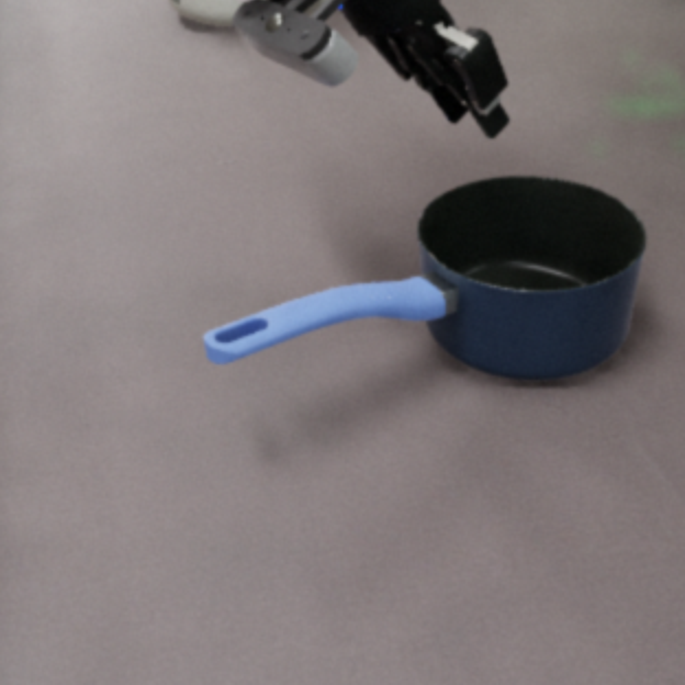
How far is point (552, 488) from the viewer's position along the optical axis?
0.637 meters

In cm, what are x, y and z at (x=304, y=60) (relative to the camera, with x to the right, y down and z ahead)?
(-2.3, -17.4, 60.0)

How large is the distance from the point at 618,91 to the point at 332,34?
0.636m

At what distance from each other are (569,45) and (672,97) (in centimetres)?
20.2

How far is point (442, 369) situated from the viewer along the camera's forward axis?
0.737 metres

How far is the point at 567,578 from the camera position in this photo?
582mm

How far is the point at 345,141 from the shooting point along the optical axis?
3.455 ft

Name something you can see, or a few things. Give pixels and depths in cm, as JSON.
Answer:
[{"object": "saucepan", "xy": [554, 273], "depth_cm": 82.1}]

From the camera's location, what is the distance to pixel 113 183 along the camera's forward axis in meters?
1.000

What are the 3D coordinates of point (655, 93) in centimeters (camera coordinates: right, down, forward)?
(36.5, -29.1, 112.0)

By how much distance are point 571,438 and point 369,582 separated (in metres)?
0.175

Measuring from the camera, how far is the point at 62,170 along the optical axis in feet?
3.376

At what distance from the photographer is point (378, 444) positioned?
0.678m

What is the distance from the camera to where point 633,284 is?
697mm
